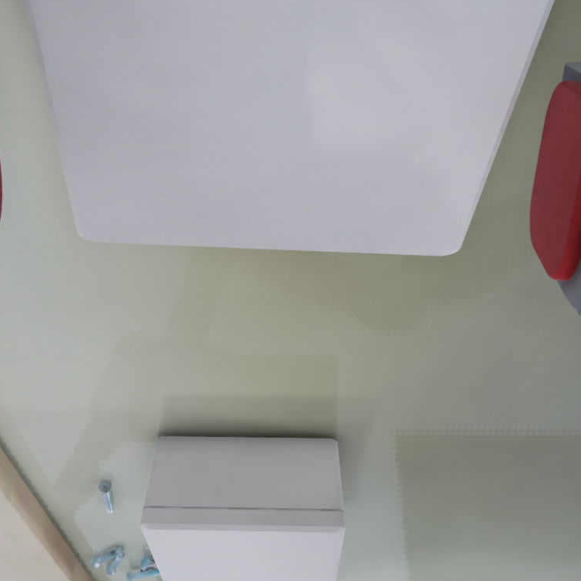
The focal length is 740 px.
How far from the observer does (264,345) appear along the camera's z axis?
279 mm

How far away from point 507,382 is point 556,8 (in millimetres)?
168

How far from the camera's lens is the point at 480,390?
0.304m

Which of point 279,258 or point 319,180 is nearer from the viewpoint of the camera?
point 319,180

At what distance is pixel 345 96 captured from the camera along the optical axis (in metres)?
0.133

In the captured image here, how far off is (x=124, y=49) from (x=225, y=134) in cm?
2.5

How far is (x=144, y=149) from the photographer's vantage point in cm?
14.4

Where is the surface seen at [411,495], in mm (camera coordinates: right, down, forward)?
(63, 106, 391)

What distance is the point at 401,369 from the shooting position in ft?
0.957

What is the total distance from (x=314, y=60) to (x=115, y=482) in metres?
0.305

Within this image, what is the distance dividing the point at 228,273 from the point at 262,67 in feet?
0.400

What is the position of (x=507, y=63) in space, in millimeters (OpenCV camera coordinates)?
(38, -40, 128)

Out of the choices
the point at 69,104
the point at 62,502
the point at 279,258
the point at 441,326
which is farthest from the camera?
the point at 62,502

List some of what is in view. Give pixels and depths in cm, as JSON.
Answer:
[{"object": "white box", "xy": [245, 515], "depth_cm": 31.4}]

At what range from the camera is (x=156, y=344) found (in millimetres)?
279

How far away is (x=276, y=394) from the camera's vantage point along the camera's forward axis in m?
0.308

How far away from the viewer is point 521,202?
21.7 centimetres

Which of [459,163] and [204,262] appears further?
[204,262]
